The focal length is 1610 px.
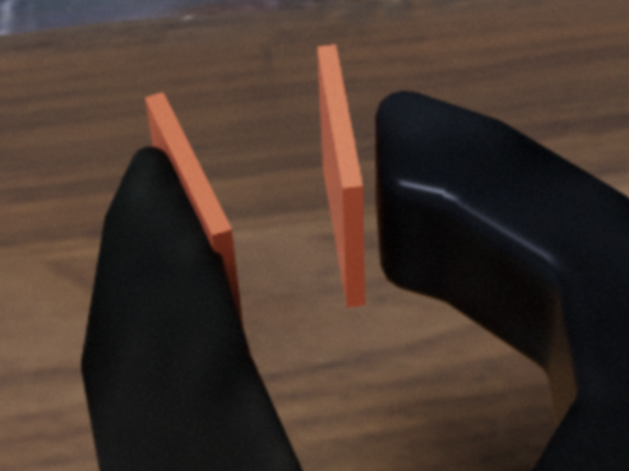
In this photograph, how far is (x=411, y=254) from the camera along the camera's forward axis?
211 millimetres

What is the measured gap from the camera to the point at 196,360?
18.4cm

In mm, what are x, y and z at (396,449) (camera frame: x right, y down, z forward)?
(16, 41, 305)

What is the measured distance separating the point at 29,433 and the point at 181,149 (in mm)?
125

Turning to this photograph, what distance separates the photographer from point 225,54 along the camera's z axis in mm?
375

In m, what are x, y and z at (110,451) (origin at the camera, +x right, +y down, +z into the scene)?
(-0.022, 0.024, 0.177)

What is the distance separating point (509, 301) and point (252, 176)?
0.153 meters

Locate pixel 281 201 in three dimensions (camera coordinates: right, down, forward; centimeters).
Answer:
(-0.7, -0.7, 34.6)

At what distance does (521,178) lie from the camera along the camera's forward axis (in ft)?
0.662

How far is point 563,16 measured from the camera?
1.242ft

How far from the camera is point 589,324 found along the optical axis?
186 mm

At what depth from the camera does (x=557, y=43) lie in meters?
0.373

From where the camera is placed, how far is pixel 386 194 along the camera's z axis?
205 millimetres

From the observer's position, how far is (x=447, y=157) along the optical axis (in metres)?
0.204

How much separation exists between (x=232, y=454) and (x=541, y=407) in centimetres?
14.4
